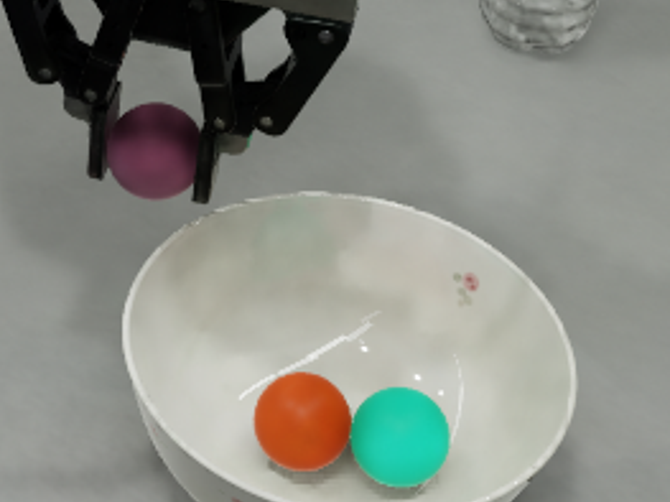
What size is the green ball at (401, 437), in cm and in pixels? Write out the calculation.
True size ≈ 4.0 cm
Edge pixels: (349, 437), (450, 437)
Size in pixels = 450 - 349 = 101 px
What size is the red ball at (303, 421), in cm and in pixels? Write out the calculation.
True size ≈ 4.0 cm
Edge pixels: (252, 421), (351, 421)
Size in pixels = 351 - 252 = 99 px
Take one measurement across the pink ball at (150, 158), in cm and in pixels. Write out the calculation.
True size ≈ 3.9 cm
Edge pixels: (146, 198), (158, 102)
Size in pixels = √((158 - 146)² + (198 - 102)²) = 97 px
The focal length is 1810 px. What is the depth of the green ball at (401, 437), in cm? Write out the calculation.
Depth = focal length × true size / size in pixels = 1810 × 4.0 / 101 = 71.7 cm
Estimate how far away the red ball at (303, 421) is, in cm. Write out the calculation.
Depth = focal length × true size / size in pixels = 1810 × 4.0 / 99 = 73.1 cm
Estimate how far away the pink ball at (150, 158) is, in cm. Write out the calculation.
Depth = focal length × true size / size in pixels = 1810 × 3.9 / 97 = 72.8 cm
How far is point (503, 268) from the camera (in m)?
0.75
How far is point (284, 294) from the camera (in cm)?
78.9
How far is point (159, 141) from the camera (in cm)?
71.3
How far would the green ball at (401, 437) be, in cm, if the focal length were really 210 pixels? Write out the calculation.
Depth = focal length × true size / size in pixels = 210 × 4.0 / 101 = 8.3 cm
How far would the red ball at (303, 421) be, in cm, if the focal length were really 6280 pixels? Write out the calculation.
Depth = focal length × true size / size in pixels = 6280 × 4.0 / 99 = 253.7 cm
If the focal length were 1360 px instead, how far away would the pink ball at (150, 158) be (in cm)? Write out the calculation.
Depth = focal length × true size / size in pixels = 1360 × 3.9 / 97 = 54.7 cm
